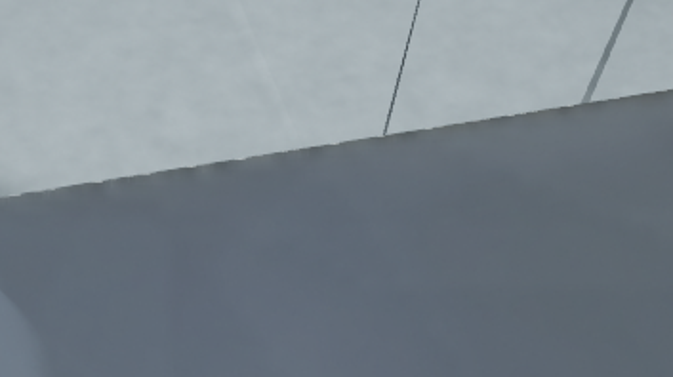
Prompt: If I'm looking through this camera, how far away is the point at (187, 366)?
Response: 20.5 inches

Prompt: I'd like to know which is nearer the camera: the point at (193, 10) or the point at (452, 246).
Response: the point at (452, 246)

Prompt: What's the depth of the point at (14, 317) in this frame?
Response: 20.7 inches

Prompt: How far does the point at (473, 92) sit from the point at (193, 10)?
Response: 1.9 inches

